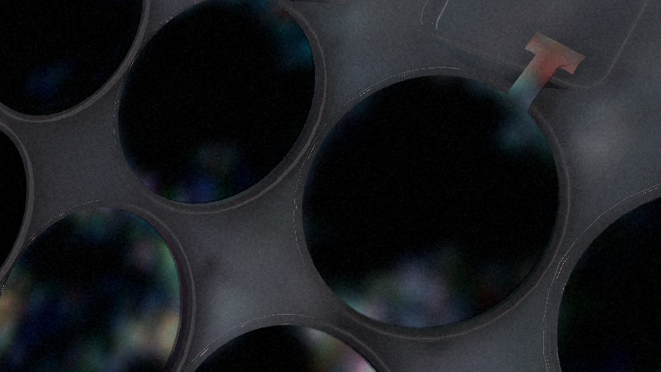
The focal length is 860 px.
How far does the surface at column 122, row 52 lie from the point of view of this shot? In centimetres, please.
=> approximately 18.9 centimetres
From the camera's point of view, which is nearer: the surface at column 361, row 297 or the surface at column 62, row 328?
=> the surface at column 361, row 297
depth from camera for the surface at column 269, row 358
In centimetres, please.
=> approximately 15.2 centimetres
